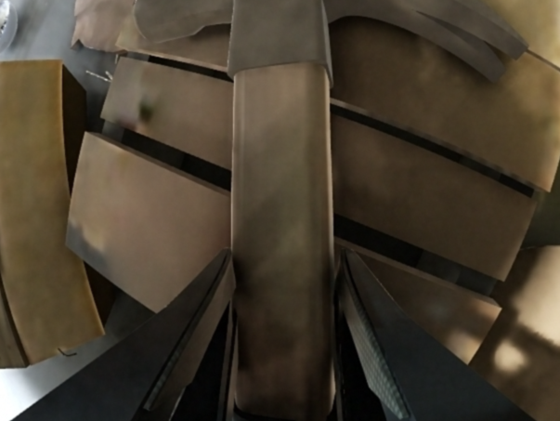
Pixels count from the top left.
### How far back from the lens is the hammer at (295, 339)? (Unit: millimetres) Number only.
80

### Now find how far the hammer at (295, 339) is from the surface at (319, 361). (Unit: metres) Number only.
0.009

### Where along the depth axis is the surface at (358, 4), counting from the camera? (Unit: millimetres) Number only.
92

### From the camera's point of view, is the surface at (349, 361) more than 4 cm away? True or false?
true

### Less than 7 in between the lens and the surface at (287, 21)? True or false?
true

